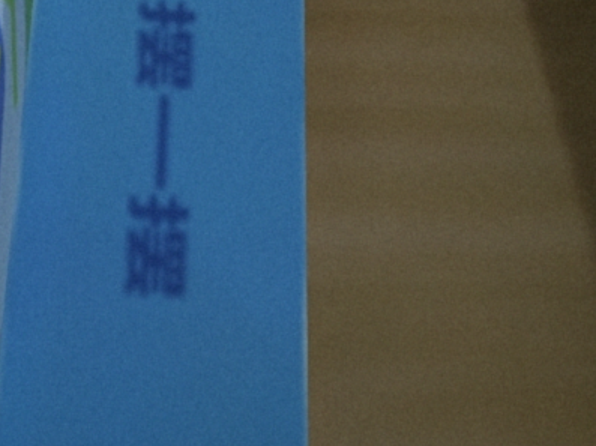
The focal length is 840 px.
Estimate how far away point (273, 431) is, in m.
0.07
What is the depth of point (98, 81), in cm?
7.6
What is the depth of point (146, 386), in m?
0.07
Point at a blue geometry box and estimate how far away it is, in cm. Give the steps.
Position in the image: (108, 278)
Edges: (22, 108), (304, 108)
Apparent span = 304 − 22 = 282 px
Actual span ≈ 2.5 cm
Depth = focal length × actual span ÷ apparent span = 840 × 2.5 ÷ 282 = 7.4 cm
